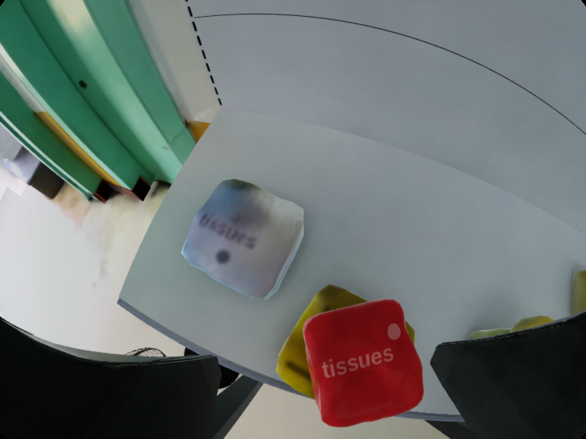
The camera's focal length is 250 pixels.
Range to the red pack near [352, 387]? 12.6 cm
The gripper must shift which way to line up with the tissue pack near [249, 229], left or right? left
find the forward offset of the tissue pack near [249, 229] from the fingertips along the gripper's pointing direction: 15.9 cm
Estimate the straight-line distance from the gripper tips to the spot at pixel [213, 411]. 40.3 cm
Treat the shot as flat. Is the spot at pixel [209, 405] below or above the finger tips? below
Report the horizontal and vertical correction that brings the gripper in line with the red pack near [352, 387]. right by 2.2 cm; down by 6.4 cm
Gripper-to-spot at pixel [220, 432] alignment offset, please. left by 12.9 cm; down by 32.8 cm
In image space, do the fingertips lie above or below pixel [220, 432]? above
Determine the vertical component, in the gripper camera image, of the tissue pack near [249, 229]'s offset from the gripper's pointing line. up by 0.1 cm
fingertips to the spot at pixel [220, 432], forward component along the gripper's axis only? 12.4 cm
